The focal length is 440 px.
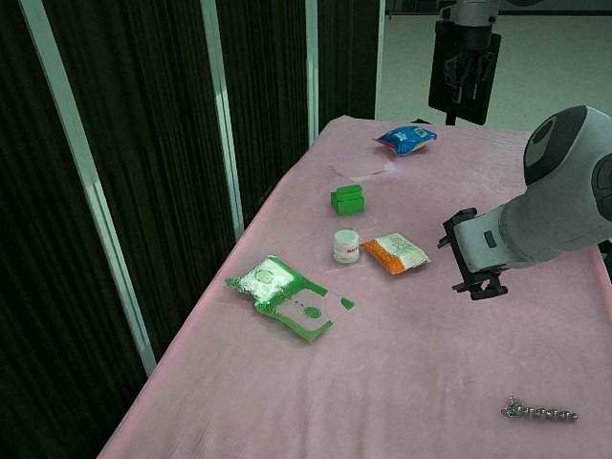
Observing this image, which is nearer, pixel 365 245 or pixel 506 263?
pixel 506 263

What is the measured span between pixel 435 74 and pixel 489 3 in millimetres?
1231

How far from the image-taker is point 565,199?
457mm

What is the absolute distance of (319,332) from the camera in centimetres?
74.9

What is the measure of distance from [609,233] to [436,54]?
6.000ft

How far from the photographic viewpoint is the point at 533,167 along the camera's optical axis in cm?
51.9

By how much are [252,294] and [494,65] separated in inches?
61.49

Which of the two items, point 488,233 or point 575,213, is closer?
point 575,213

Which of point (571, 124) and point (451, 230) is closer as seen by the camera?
point (571, 124)

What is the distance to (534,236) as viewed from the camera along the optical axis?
1.677ft

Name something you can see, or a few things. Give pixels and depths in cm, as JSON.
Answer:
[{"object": "green toy block", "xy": [345, 195], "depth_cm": 103.7}]

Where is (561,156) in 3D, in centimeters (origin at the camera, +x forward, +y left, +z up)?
(49.0, -28.2, 8.1)

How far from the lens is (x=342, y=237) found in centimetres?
90.0

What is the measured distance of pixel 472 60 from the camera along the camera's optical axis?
100.8 centimetres

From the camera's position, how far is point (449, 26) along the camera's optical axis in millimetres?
1022

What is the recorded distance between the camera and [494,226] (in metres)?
0.56

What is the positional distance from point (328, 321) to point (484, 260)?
317 mm

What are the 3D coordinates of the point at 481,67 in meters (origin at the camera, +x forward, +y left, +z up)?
(1.031, -0.407, 0.376)
